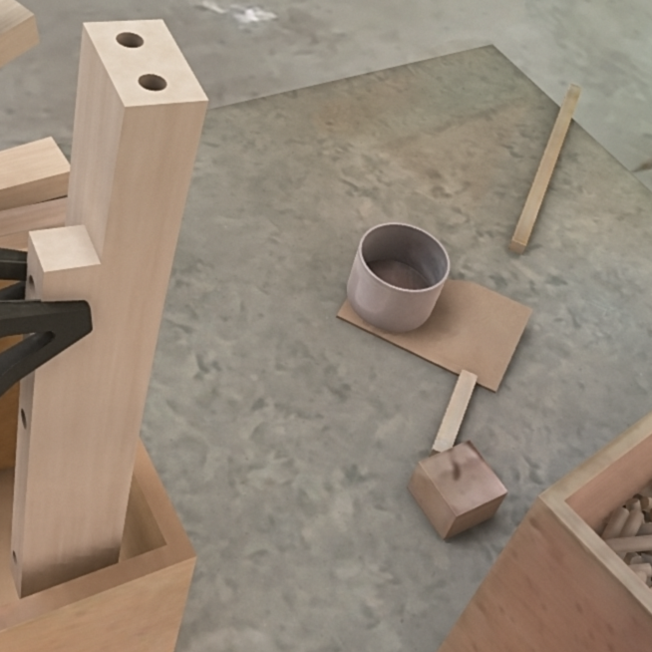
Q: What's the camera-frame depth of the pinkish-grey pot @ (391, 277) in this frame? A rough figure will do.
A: Roughly 0.99 meters.
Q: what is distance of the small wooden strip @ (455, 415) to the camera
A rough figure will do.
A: Roughly 0.91 meters.
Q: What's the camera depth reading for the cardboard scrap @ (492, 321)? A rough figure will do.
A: Roughly 0.98 meters.
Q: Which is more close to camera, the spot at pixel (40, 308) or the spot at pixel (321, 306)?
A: The spot at pixel (40, 308).
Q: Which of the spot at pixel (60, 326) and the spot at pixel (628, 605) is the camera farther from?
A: The spot at pixel (628, 605).
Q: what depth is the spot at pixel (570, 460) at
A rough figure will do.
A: Roughly 0.92 meters.
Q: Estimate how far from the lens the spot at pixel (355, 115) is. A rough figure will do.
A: Roughly 1.15 meters.
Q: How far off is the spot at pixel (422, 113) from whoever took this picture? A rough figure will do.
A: Roughly 1.18 meters.
